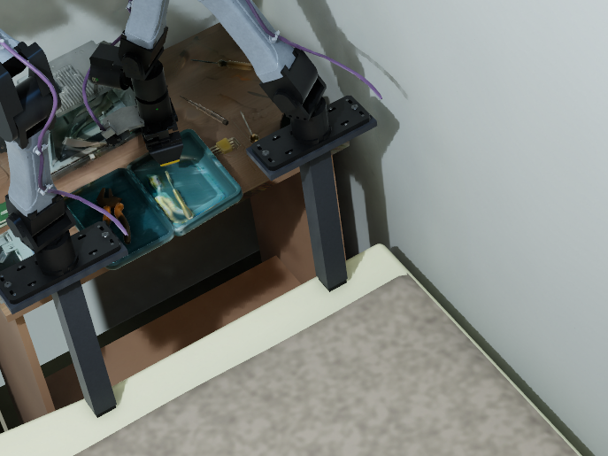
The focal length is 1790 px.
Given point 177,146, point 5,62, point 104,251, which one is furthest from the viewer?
point 177,146

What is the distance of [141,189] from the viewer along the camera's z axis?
10.513 ft

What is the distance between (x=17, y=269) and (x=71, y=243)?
4.08 inches

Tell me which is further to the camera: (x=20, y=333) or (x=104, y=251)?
(x=20, y=333)

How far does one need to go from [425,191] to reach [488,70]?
483 millimetres

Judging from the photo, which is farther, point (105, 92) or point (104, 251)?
point (105, 92)

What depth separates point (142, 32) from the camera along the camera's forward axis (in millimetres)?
2935

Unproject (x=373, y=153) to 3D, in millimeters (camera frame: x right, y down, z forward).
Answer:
(126, -136, 3282)

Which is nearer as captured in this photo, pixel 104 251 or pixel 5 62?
pixel 5 62

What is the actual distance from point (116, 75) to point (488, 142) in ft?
2.17

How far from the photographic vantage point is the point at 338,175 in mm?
3502

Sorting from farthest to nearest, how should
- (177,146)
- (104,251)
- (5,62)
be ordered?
(177,146), (104,251), (5,62)

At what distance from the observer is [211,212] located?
10.328 ft

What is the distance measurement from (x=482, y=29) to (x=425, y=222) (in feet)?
2.07

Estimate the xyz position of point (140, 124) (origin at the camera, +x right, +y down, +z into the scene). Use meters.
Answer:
(-0.283, -0.179, 3.092)

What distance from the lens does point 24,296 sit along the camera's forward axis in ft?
9.21

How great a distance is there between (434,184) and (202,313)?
86.8cm

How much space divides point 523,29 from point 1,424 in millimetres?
1507

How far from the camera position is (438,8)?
2.75 meters

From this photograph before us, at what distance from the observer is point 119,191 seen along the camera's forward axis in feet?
10.58

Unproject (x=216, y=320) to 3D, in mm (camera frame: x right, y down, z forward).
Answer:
(-185, 194, 3781)

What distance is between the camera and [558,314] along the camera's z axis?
9.474 feet

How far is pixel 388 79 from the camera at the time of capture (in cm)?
305.6
